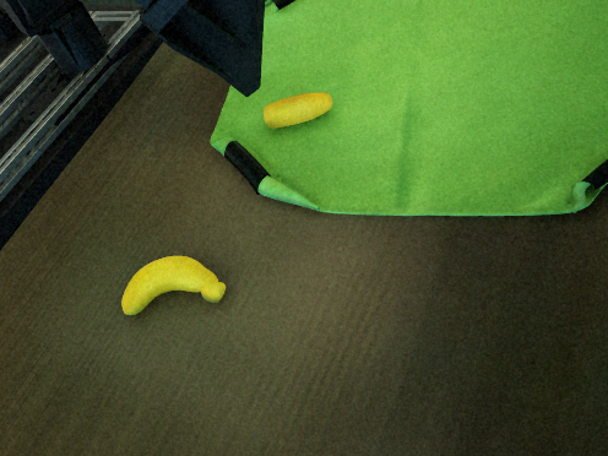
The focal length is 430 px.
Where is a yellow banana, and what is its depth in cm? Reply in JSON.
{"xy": [147, 286], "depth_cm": 26.9}
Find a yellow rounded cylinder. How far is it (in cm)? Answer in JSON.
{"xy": [310, 108], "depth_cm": 30.4}
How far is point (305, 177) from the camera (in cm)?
29.3
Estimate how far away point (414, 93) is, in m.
0.298
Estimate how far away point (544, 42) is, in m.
0.285
